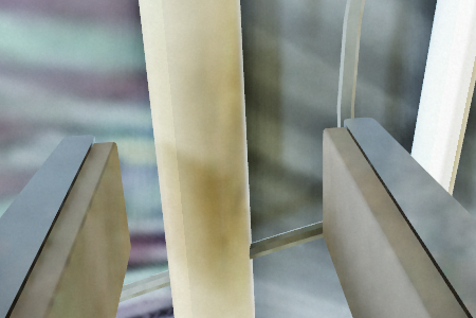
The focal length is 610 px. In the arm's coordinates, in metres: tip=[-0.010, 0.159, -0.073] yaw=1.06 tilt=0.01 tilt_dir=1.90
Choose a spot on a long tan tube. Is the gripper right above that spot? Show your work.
Long tan tube: pixel (182, 75)
Spot straight below the gripper: (222, 173)
Offset right in the image ≈ -0.004 m
Offset up in the image ≈ 0.016 m
Image right, in the arm's axes = (cos(yaw), sin(yaw)) = (cos(1.06), sin(1.06)) = (0.489, 0.872)
Image up, in the arm's axes = (-sin(yaw), cos(yaw)) = (-0.872, 0.489)
Move = offset right × image right + offset up × image up = -0.004 × (0.489, 0.872) + 0.016 × (-0.872, 0.489) = (-0.016, 0.004) m
Target = tip + move = (-0.010, 0.159) + (-0.016, 0.004) = (-0.026, 0.163) m
Length of the move = √((-0.016)² + 0.004²) = 0.016 m
Lined up (within 0.02 m)? 0.016 < 0.02, so yes
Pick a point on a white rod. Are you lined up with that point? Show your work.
White rod: pixel (459, 39)
Spot straight below the gripper: (222, 173)
Offset right in the image ≈ 0.037 m
Offset up in the image ≈ 0.017 m
Image right, in the arm's axes = (cos(yaw), sin(yaw)) = (cos(1.06), sin(1.06)) = (0.489, 0.872)
Image up, in the arm's axes = (-sin(yaw), cos(yaw)) = (-0.872, 0.489)
Move = offset right × image right + offset up × image up = 0.037 × (0.489, 0.872) + 0.017 × (-0.872, 0.489) = (0.003, 0.041) m
Target = tip + move = (-0.010, 0.159) + (0.003, 0.041) = (-0.007, 0.200) m
Length of the move = √(0.003² + 0.041²) = 0.041 m
Lined up (within 0.02 m)? 0.041 ≥ 0.02, so no
